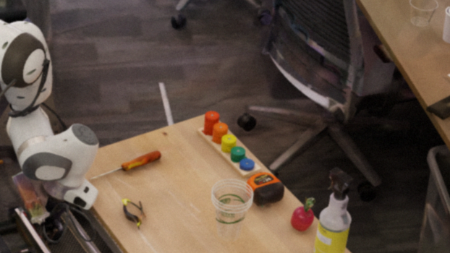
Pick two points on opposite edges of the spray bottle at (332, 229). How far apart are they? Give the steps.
Physical size ~ 6.8 cm
Endpoints: (317, 226), (348, 233)
Size in the image = sqrt((348 - 317)**2 + (233 - 226)**2) = 32 px
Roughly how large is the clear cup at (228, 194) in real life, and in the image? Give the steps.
Physical size ~ 9.2 cm
Endpoints: (211, 194), (253, 194)
Size in the image = 253 - 211 = 42 px
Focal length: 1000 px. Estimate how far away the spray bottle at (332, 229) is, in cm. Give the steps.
Distance from the camera = focal length * physical size / size in the image = 1000 * 6.8 / 32 = 212.5 cm
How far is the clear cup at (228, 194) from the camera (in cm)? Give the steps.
Distance from the camera = focal length * physical size / size in the image = 1000 * 9.2 / 42 = 219.0 cm
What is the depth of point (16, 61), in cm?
183.0
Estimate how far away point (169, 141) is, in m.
2.583
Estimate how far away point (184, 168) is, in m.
2.503
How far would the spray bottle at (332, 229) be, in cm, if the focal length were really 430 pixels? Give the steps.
Distance from the camera = focal length * physical size / size in the image = 430 * 6.8 / 32 = 91.4 cm
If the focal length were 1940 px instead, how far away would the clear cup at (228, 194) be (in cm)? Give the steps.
Distance from the camera = focal length * physical size / size in the image = 1940 * 9.2 / 42 = 425.0 cm
